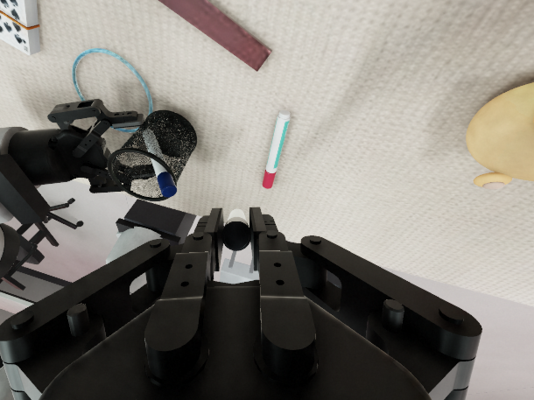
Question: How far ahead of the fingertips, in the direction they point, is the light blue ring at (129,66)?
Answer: Approximately 21.1 cm

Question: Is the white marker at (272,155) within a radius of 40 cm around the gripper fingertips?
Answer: Yes

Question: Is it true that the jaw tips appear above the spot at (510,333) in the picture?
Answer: Yes

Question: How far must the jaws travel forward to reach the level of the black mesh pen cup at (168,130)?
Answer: Approximately 18.4 cm

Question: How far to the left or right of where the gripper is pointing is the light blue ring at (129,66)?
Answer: 14.6 cm left

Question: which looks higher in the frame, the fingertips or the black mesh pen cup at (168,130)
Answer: The black mesh pen cup at (168,130)

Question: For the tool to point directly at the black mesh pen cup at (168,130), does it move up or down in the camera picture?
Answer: Up

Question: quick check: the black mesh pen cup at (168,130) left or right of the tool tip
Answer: Left

